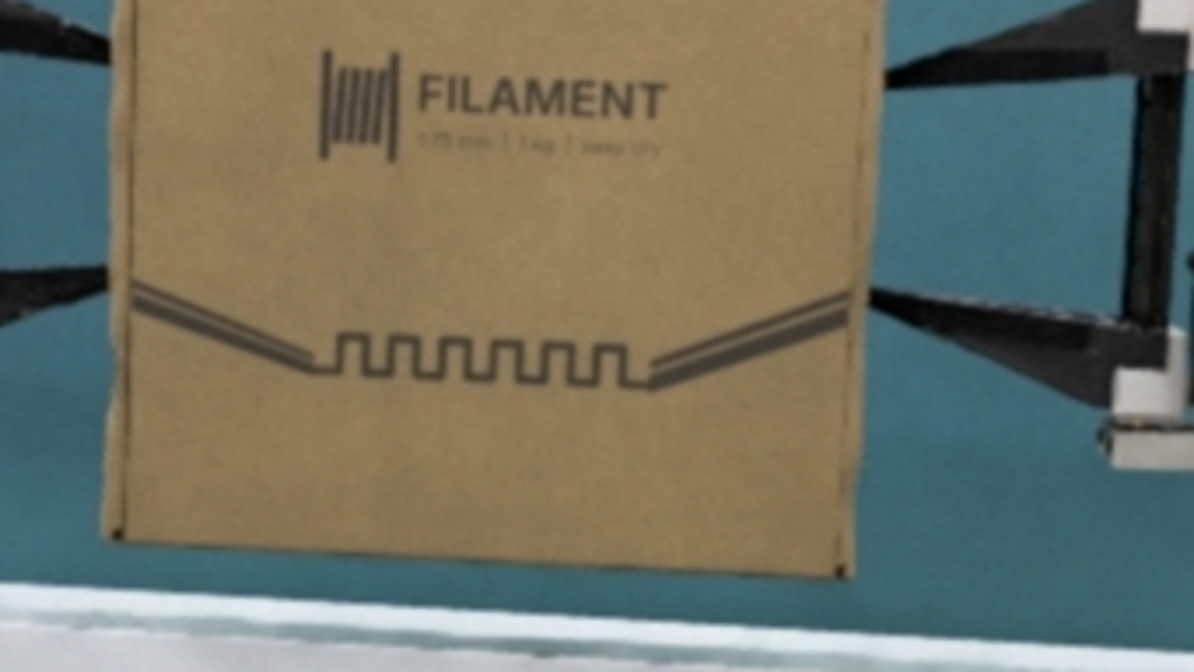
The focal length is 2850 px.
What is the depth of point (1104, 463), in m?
1.100
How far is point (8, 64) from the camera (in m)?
1.138
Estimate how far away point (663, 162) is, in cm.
79.2
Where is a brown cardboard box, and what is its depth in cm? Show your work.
Location: (411, 316)
Edge pixels: (112, 194), (875, 221)
Size in the image = sqrt((875 - 112)^2 + (221 - 194)^2) = 763 px
True size: about 21.4 cm
Depth = focal length * true size / size in the image = 2850 * 21.4 / 763 = 79.9 cm
